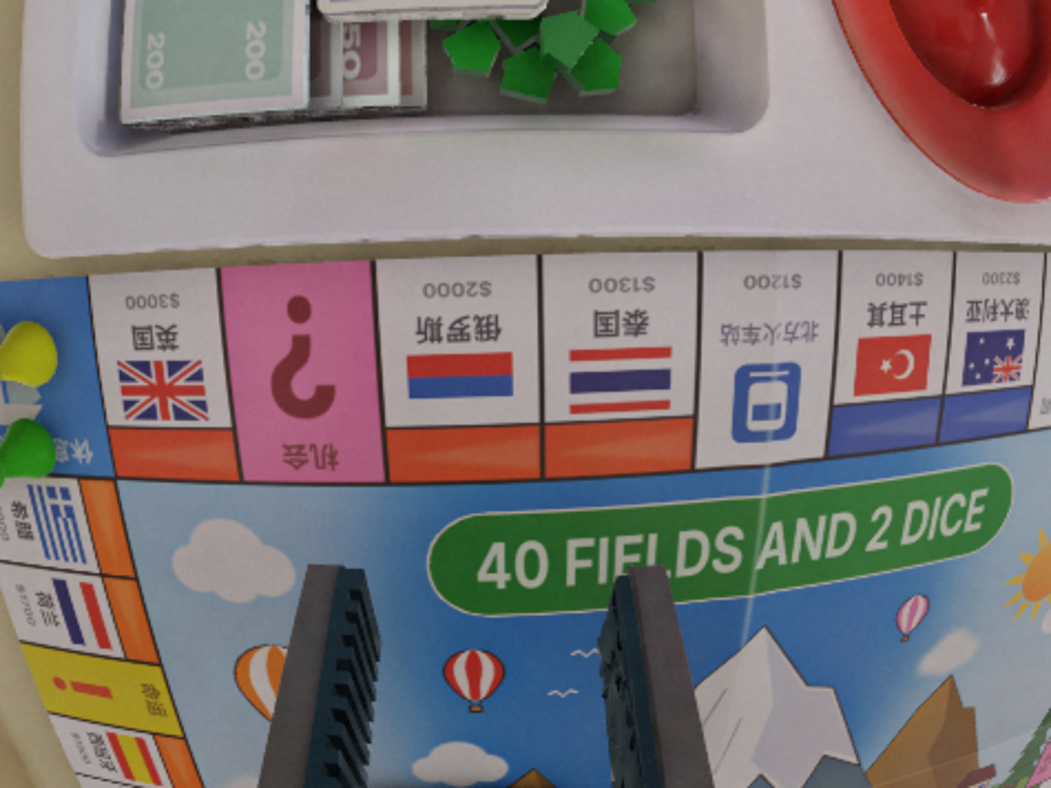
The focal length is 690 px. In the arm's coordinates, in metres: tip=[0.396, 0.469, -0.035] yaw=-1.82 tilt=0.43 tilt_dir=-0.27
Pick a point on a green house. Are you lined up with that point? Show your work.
Green house: pixel (467, 45)
Going straight down, the gripper lands at: (484, 485)
Gap right in the image ~ -0.003 m
Gap up in the image ~ 0.098 m
Image right, in the arm's axes = (cos(yaw), sin(yaw)) = (cos(-1.82), sin(-1.82)) = (-0.247, -0.969)
Image up, in the arm's axes = (-sin(yaw), cos(yaw)) = (0.969, -0.247)
Move = gap right * image right + gap up * image up = -0.003 * (-0.247, -0.969) + 0.098 * (0.969, -0.247) = (0.096, -0.021) m
Goal = tip + move = (0.396, 0.469) + (0.096, -0.021) = (0.492, 0.448) m
Length of the move = sqrt(0.096**2 + (-0.021)**2) = 0.098 m
Lined up (within 0.02 m)? 0.098 >= 0.02, so no
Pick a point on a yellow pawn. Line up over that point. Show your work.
Yellow pawn: pixel (34, 353)
Going straight down, the gripper lands at: (484, 485)
Gap right in the image ~ -0.111 m
Gap up in the image ~ 0.033 m
Image right, in the arm's axes = (cos(yaw), sin(yaw)) = (cos(-1.82), sin(-1.82)) = (-0.247, -0.969)
Image up, in the arm's axes = (-sin(yaw), cos(yaw)) = (0.969, -0.247)
Move = gap right * image right + gap up * image up = -0.111 * (-0.247, -0.969) + 0.033 * (0.969, -0.247) = (0.059, 0.099) m
Goal = tip + move = (0.396, 0.469) + (0.059, 0.099) = (0.455, 0.568) m
Length of the move = sqrt(0.059**2 + 0.099**2) = 0.115 m
Lined up before the move (within 0.02 m)? 0.115 >= 0.02, so no
